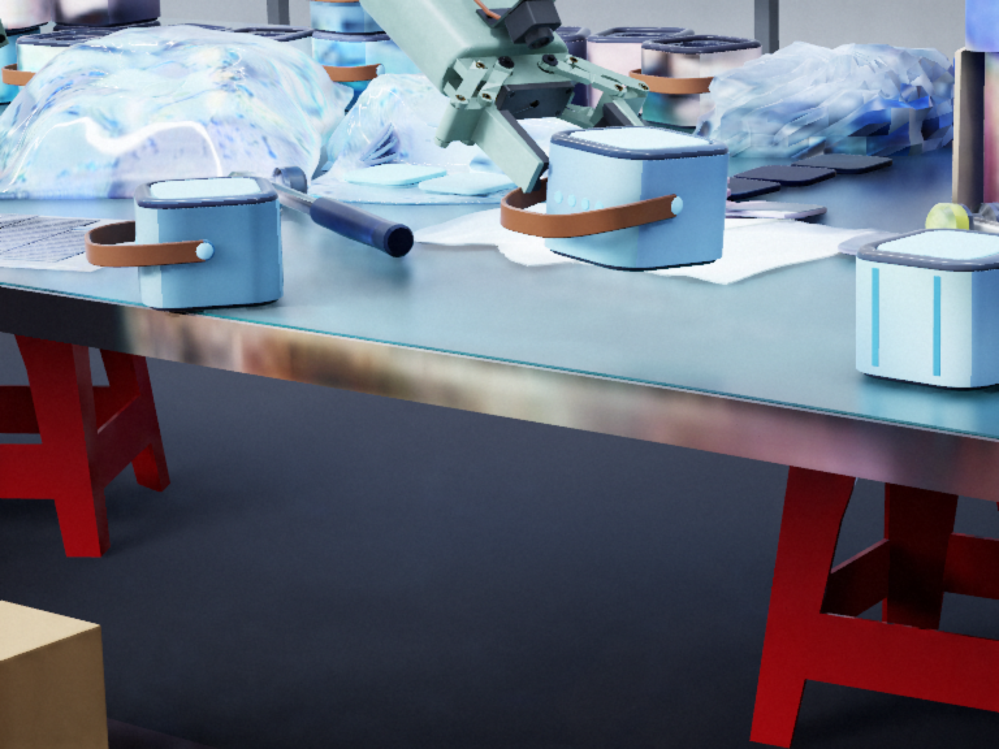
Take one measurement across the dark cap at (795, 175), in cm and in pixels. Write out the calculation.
Real size ≈ 6.8 cm
Edges: (739, 172), (829, 178)
Apparent size = √((829 − 739)² + (178 − 172)²) = 90 px
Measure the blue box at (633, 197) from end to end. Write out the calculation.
Real size ≈ 12.3 cm
Edges: (512, 190), (725, 204)
Apparent size = √((725 − 512)² + (204 − 190)²) = 213 px
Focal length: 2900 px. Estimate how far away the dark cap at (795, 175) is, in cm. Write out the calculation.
Distance = focal length × real size / apparent size = 2900 × 6.8 / 90 = 219.1 cm
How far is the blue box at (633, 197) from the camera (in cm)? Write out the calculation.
Distance = focal length × real size / apparent size = 2900 × 12.3 / 213 = 167.5 cm
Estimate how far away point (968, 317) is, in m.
1.505
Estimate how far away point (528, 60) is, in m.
1.756
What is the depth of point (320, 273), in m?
1.889
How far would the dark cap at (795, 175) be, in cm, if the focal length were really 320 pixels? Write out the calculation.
Distance = focal length × real size / apparent size = 320 × 6.8 / 90 = 24.2 cm
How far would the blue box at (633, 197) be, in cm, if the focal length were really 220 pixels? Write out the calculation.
Distance = focal length × real size / apparent size = 220 × 12.3 / 213 = 12.7 cm
